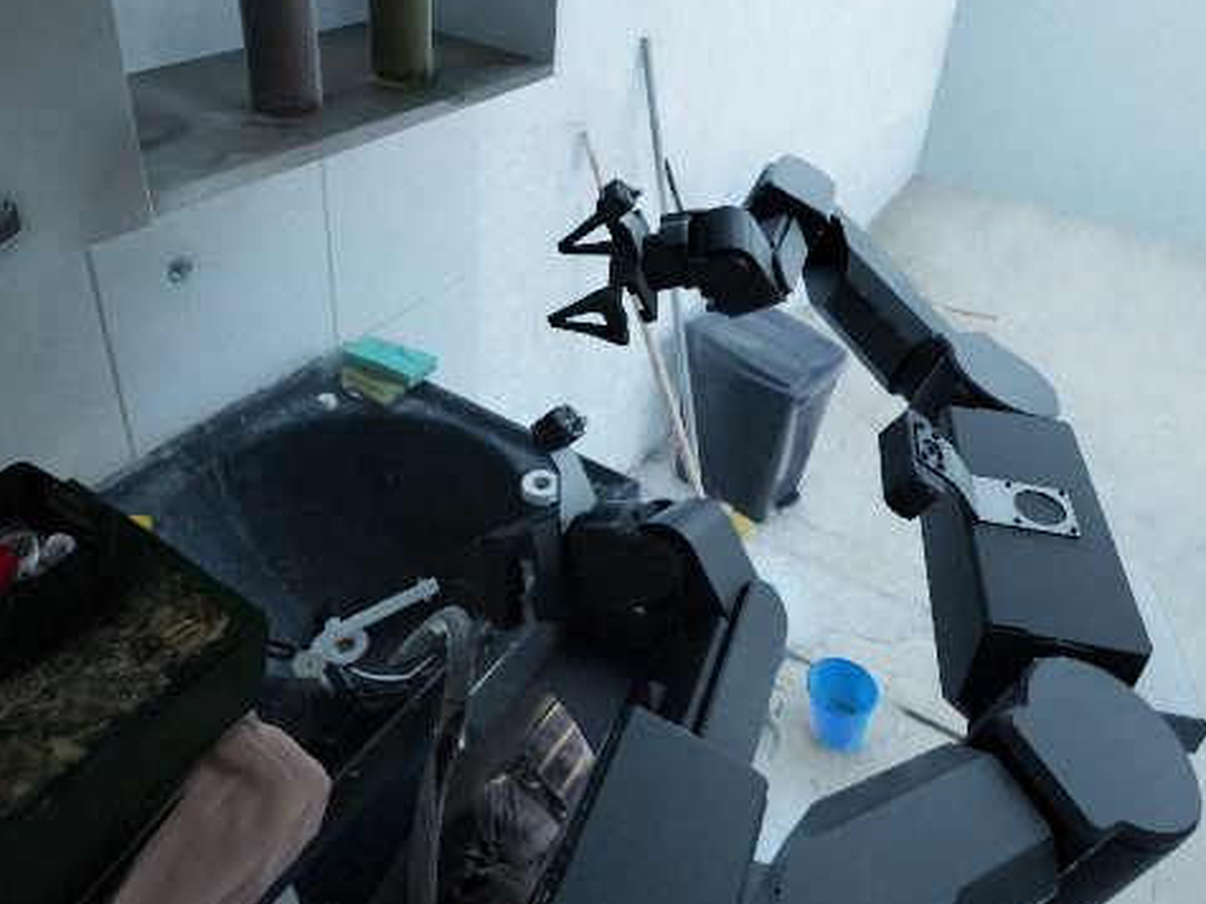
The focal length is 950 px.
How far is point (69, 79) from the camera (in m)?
0.635
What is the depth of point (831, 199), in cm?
111.2
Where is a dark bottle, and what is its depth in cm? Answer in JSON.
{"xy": [290, 8], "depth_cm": 85.5}
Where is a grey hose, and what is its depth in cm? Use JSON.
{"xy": [427, 821], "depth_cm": 92.4}
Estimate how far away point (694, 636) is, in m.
0.585
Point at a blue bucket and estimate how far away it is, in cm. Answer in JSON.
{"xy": [851, 707], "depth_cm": 210.4}
